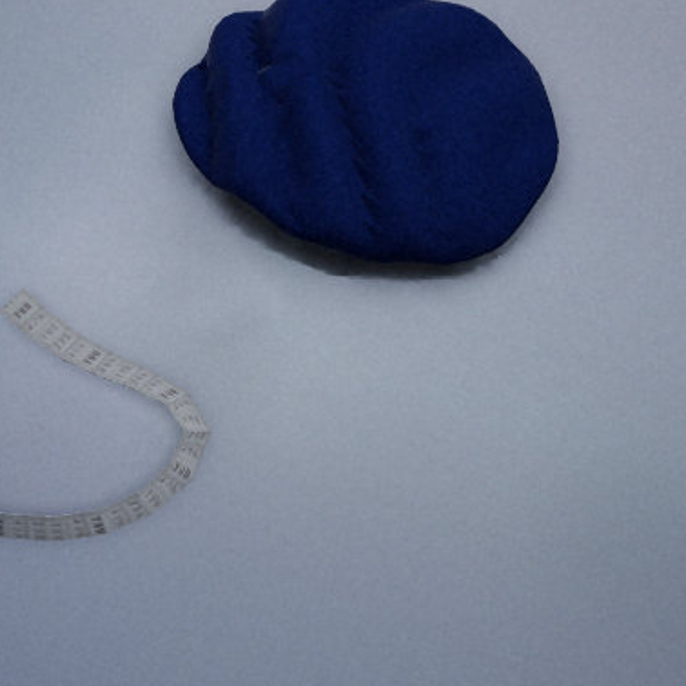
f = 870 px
Query: Any idea how far the white tape measure @ (146, 503) is from the surface at (480, 204)? Round it.
Result: Around 25 centimetres, point to point.
Query: Tell me how far into the scene the white tape measure @ (146, 503) sits, measured from the camera. Round it.
Result: I'd say 46 centimetres.
Query: Give the depth of the surface at (663, 285) relative to the camera. Round it.
Result: Depth: 52 centimetres.
Query: Find the distance between the surface at (345, 463) and the camera. Round it.
Result: Roughly 48 centimetres.
Query: Give me the depth of the surface at (438, 632). Round it.
Result: The surface at (438, 632) sits about 45 centimetres away.
Query: Tell me how far into the scene the surface at (480, 204) sits, measured from the camera. Round it.
Result: The camera is 50 centimetres from the surface at (480, 204).
Query: So how far is the surface at (438, 632) from the surface at (550, 303)? Round it.
Result: The distance is about 20 centimetres.
Query: Along the viewing direction, how far away is the surface at (224, 311)? Round it.
Result: Somewhere near 51 centimetres.
